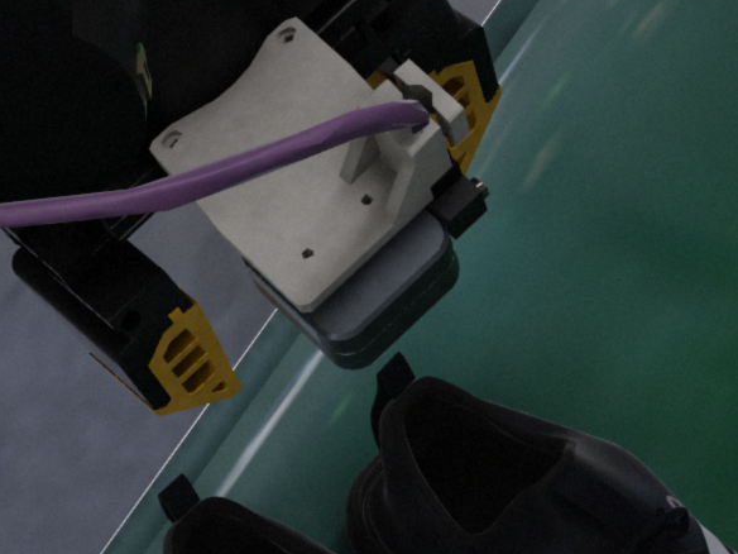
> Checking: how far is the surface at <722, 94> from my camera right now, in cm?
I'd say 110.6 centimeters.
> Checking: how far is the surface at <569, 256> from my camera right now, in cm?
I'd say 107.8 centimeters.
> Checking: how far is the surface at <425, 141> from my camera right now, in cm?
I'd say 70.6 centimeters.
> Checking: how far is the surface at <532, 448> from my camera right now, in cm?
I'd say 99.2 centimeters.
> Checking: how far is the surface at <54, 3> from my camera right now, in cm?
I'd say 63.7 centimeters.
